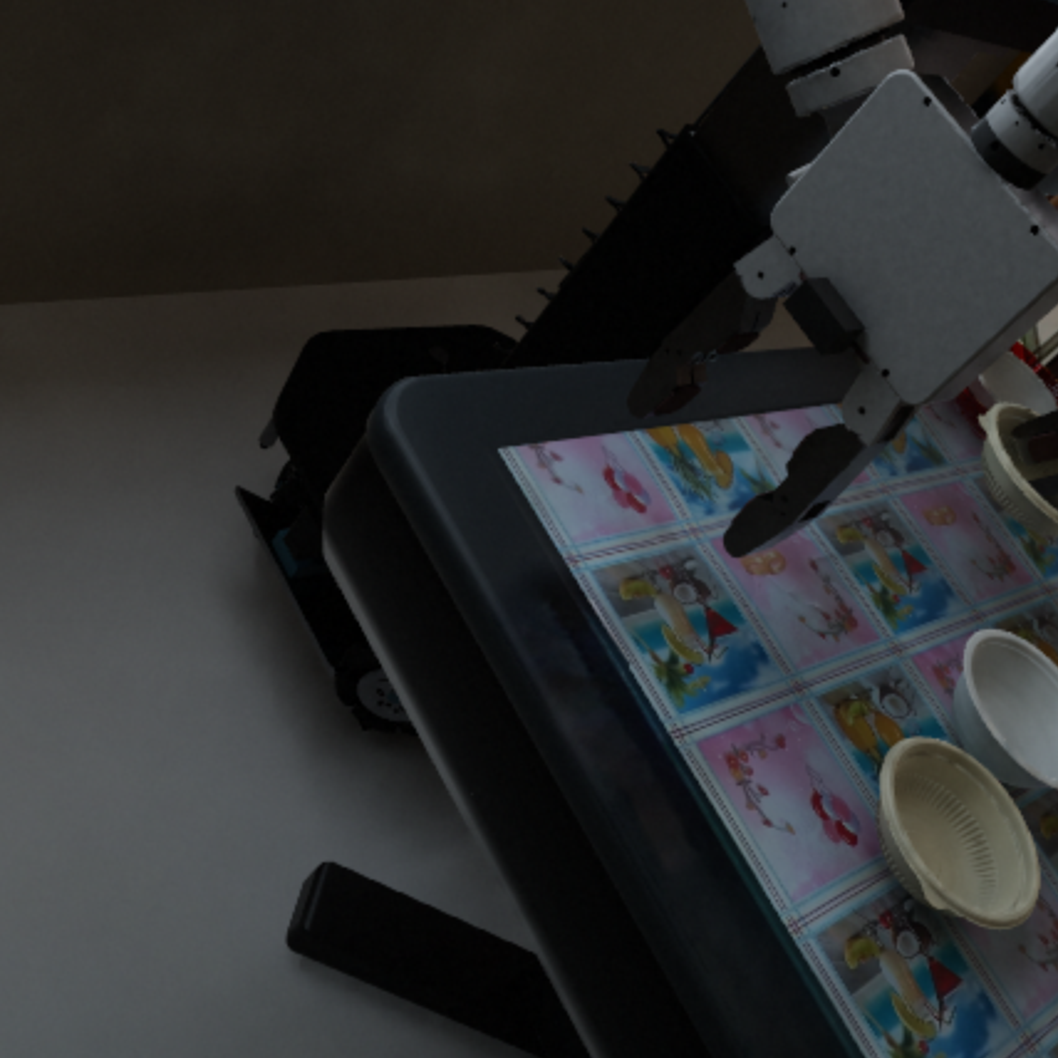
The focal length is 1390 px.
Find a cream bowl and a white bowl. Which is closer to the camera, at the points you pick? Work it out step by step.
Cream bowl: at (977, 848), depth ≈ 105.5 cm
White bowl: at (1036, 724), depth ≈ 119.7 cm
Comparison: 105.5 < 119.7
Closer: cream bowl
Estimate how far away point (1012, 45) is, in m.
1.257
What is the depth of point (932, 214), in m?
0.774
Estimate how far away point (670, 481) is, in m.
1.145
